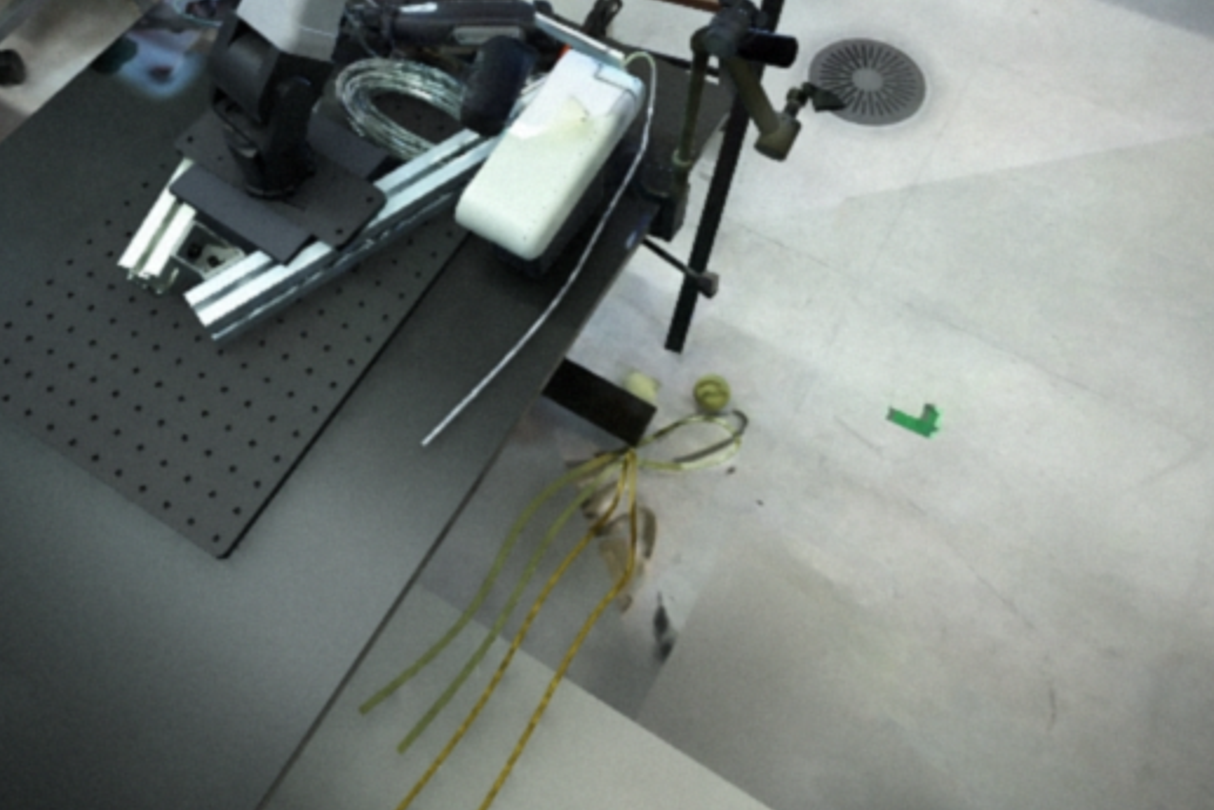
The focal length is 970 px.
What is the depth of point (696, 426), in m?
1.579
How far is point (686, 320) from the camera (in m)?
1.602
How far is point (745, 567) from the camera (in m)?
1.465
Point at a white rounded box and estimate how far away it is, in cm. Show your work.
Position in the image: (571, 149)
Endpoints: (502, 258), (596, 40)
Apparent size = sqrt((596 - 502)^2 + (258 - 40)^2) = 237 px
Actual size ≈ 20.5 cm
Depth = focal length * actual size / apparent size = 970 * 20.5 / 237 = 83.9 cm
